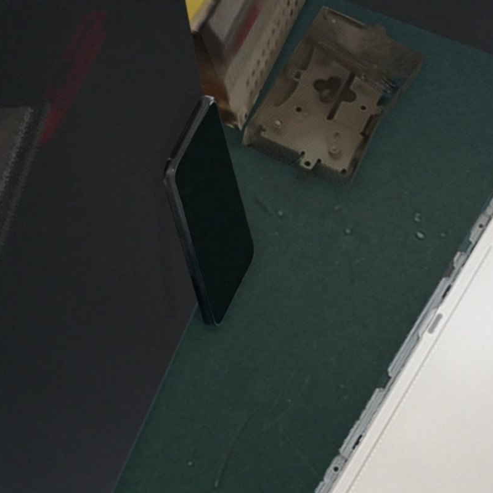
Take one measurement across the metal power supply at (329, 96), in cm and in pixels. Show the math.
Actual span ≈ 8.1 cm
Endpoints: (283, 67), (377, 126)
Span in the image = √((377 - 283)² + (126 - 67)²) = 111 px
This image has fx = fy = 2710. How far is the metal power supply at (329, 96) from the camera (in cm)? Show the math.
Depth = focal length × actual span / span in the image = 2710 × 8.1 / 111 = 197.8 cm
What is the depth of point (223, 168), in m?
1.774
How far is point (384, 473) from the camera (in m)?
1.709
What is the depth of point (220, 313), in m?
1.815
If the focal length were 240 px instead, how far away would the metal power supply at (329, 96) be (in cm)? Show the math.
Depth = focal length × actual span / span in the image = 240 × 8.1 / 111 = 17.5 cm
